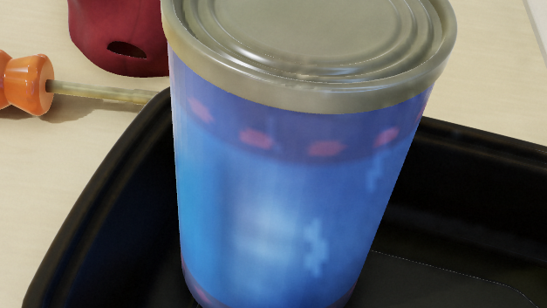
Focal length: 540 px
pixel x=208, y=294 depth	18.7 centimeters
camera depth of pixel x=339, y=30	13.4 centimeters
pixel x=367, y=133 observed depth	12.5 centimeters
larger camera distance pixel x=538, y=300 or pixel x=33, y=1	Pixel x=33, y=1
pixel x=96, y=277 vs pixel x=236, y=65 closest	Pixel x=236, y=65
